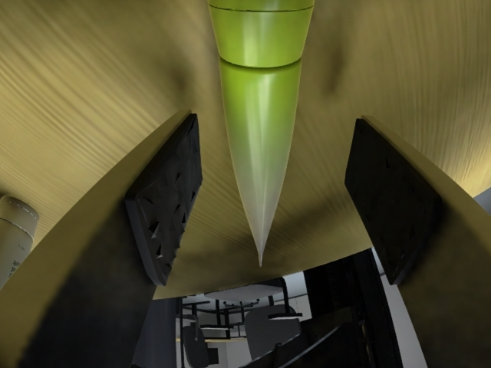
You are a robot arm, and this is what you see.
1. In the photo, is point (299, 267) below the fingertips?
Yes.
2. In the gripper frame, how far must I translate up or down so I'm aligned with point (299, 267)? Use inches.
You'd move 8 in down.
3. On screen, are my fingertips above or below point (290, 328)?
The fingertips appear above point (290, 328) in the 2D image.
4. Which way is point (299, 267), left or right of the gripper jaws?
From what I can see, right.
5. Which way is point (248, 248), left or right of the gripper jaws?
From what I can see, left.
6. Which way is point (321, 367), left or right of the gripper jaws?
From what I can see, right.
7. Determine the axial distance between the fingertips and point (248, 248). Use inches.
3 in from the fingertips.
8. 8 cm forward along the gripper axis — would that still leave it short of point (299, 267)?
yes
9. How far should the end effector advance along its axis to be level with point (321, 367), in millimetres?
Point (321, 367) is 33 mm ahead.
